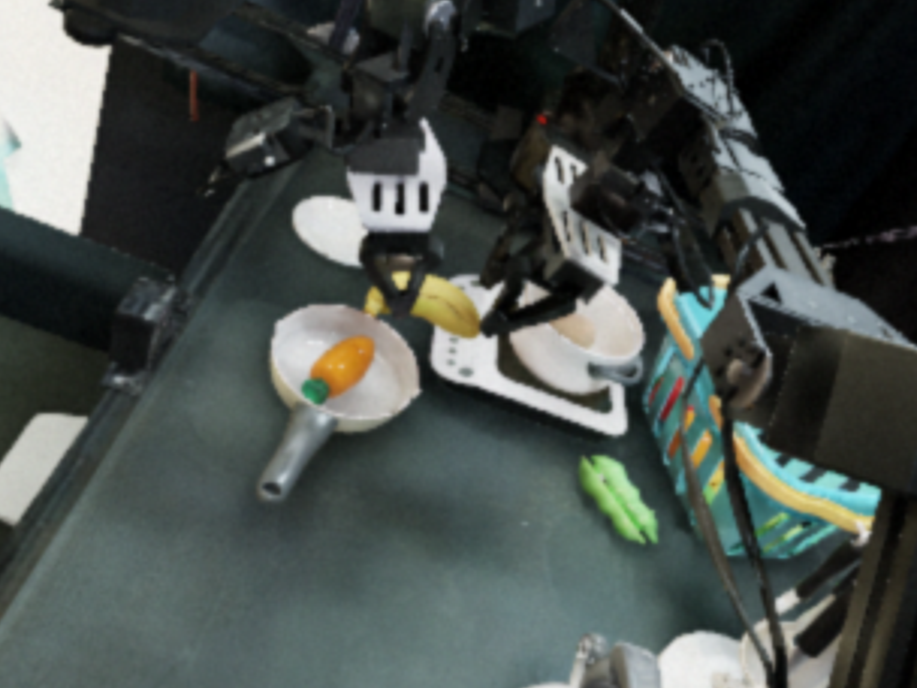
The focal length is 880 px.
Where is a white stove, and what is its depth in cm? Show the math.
Position in the image: (589, 417)
Opposite edges: (432, 346), (623, 417)
Size in pixels = sqrt((623 - 432)^2 + (417 - 346)^2) = 204 px
Actual size: about 18.1 cm
Distance from the camera = focal length * actual size / size in pixels = 880 * 18.1 / 204 = 78.1 cm
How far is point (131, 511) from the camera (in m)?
0.540
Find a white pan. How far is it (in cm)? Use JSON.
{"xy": [375, 396], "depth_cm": 70.3}
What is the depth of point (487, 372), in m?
0.741
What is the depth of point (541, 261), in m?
0.590
